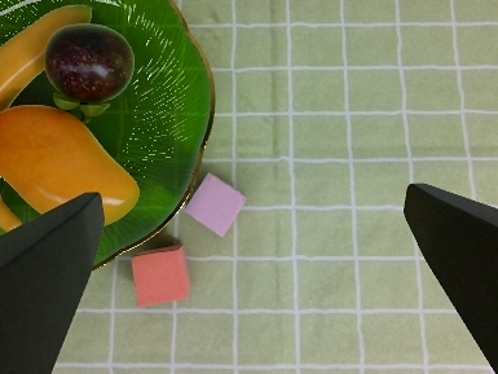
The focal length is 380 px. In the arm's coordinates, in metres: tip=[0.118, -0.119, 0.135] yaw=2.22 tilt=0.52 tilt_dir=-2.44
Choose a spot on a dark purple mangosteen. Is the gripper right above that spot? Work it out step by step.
Dark purple mangosteen: pixel (73, 67)
Going straight down, the gripper lands at: (240, 200)
Offset right in the image ≈ -0.112 m
Offset up in the image ≈ 0.091 m
Image right, in the arm's axes = (cos(yaw), sin(yaw)) = (cos(2.22), sin(2.22)) = (-0.605, 0.797)
Image up, in the arm's axes = (-sin(yaw), cos(yaw)) = (-0.797, -0.605)
Move = offset right * image right + offset up * image up = -0.112 * (-0.605, 0.797) + 0.091 * (-0.797, -0.605) = (-0.005, -0.144) m
Target = tip + move = (0.118, -0.119) + (-0.005, -0.144) = (0.113, -0.263) m
Length of the move = sqrt((-0.005)^2 + (-0.144)^2) = 0.144 m
Lined up (within 0.02 m)? 0.144 >= 0.02, so no
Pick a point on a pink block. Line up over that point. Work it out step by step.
Pink block: pixel (212, 206)
Going straight down, the gripper lands at: (240, 200)
Offset right in the image ≈ -0.020 m
Offset up in the image ≈ -0.003 m
Image right, in the arm's axes = (cos(yaw), sin(yaw)) = (cos(2.22), sin(2.22)) = (-0.605, 0.797)
Image up, in the arm's axes = (-sin(yaw), cos(yaw)) = (-0.797, -0.605)
Move = offset right * image right + offset up * image up = -0.020 * (-0.605, 0.797) + (-0.003) * (-0.797, -0.605) = (0.014, -0.014) m
Target = tip + move = (0.118, -0.119) + (0.014, -0.014) = (0.132, -0.133) m
Length of the move = sqrt(0.014^2 + (-0.014)^2) = 0.01980 m
Lined up before the move (within 0.02 m)? 0.01980 < 0.02, so yes
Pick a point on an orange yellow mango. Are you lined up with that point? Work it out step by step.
Orange yellow mango: pixel (17, 144)
Going straight down, the gripper lands at: (240, 200)
Offset right in the image ≈ -0.149 m
Offset up in the image ≈ 0.040 m
Image right, in the arm's axes = (cos(yaw), sin(yaw)) = (cos(2.22), sin(2.22)) = (-0.605, 0.797)
Image up, in the arm's axes = (-sin(yaw), cos(yaw)) = (-0.797, -0.605)
Move = offset right * image right + offset up * image up = -0.149 * (-0.605, 0.797) + 0.040 * (-0.797, -0.605) = (0.058, -0.143) m
Target = tip + move = (0.118, -0.119) + (0.058, -0.143) = (0.176, -0.262) m
Length of the move = sqrt(0.058^2 + (-0.143)^2) = 0.154 m
Lined up (within 0.02 m)? 0.154 >= 0.02, so no
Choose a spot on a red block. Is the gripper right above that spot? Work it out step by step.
Red block: pixel (149, 275)
Going straight down, the gripper lands at: (240, 200)
Offset right in the image ≈ -0.065 m
Offset up in the image ≈ -0.050 m
Image right, in the arm's axes = (cos(yaw), sin(yaw)) = (cos(2.22), sin(2.22)) = (-0.605, 0.797)
Image up, in the arm's axes = (-sin(yaw), cos(yaw)) = (-0.797, -0.605)
Move = offset right * image right + offset up * image up = -0.065 * (-0.605, 0.797) + (-0.050) * (-0.797, -0.605) = (0.079, -0.022) m
Target = tip + move = (0.118, -0.119) + (0.079, -0.022) = (0.197, -0.141) m
Length of the move = sqrt(0.079^2 + (-0.022)^2) = 0.082 m
Lined up (within 0.02 m)? 0.082 >= 0.02, so no
